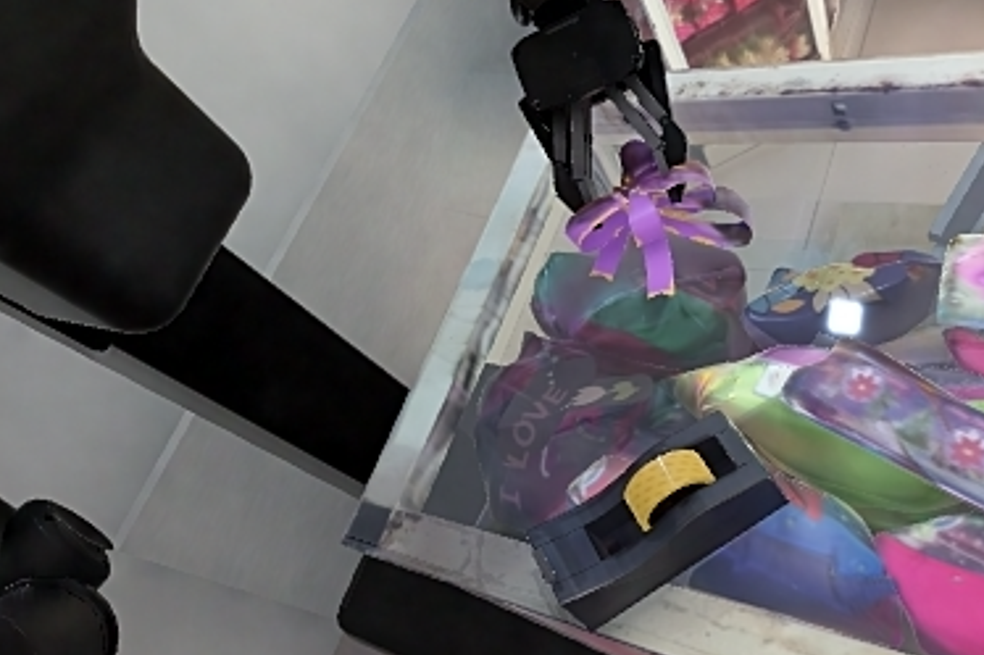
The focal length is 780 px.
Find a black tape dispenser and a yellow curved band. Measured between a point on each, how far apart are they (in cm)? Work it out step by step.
Black tape dispenser: at (622, 561), depth ≈ 43.9 cm
Yellow curved band: at (674, 469), depth ≈ 42.6 cm
Offset in the image plane ≈ 6.1 cm
Depth offset = 43.9 - 42.6 = 1.3 cm
Total distance = √(offset in the image plane² + depth offset²) = √(6.1² + 1.3²) = 6.2 cm
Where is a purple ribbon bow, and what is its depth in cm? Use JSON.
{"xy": [653, 224], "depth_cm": 50.1}
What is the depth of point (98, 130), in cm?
51.7
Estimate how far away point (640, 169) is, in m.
0.518
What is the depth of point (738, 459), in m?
0.436
